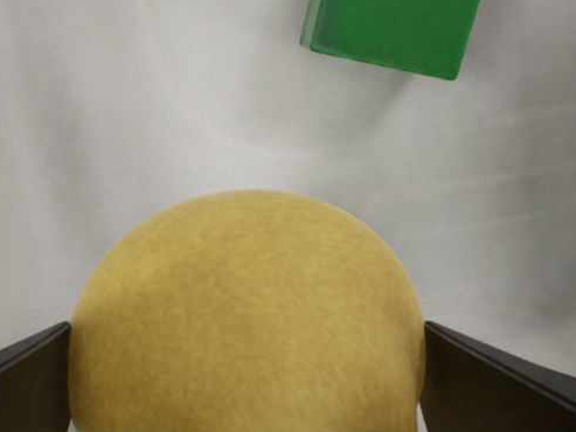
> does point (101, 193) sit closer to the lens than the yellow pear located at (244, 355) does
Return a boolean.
False
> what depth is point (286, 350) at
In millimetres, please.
91 millimetres.
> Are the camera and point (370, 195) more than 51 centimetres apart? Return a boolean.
False
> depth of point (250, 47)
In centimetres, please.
20 centimetres.
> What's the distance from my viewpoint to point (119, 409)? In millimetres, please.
104 millimetres.
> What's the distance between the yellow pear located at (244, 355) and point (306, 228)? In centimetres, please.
3 centimetres.
